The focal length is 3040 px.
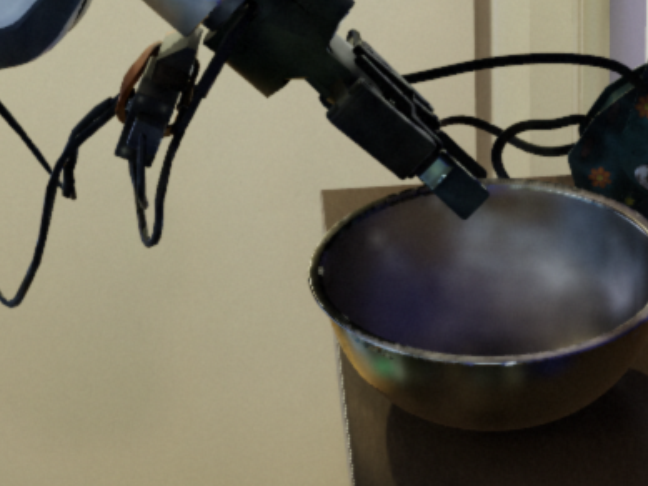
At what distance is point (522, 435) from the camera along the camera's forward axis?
1621mm

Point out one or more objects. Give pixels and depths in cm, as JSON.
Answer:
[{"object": "silver metal bowl", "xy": [435, 283], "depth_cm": 171.3}]

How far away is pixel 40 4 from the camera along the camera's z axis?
162.4 centimetres

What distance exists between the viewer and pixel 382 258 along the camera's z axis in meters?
1.698

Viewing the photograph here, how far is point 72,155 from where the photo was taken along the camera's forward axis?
176.4cm

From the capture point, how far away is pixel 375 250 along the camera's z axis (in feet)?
5.558

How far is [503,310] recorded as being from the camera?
1712mm

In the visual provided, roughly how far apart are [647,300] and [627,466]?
10.6 cm

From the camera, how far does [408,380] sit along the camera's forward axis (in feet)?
5.166

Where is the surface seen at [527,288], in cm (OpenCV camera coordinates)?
(11.5, 2.6, 171.3)

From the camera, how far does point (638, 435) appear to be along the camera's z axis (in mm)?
1617

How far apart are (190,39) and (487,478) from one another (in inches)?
11.78

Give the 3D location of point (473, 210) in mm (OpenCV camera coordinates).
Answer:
(83, -18, 1680)

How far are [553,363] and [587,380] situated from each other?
29 millimetres

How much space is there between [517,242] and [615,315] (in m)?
0.077
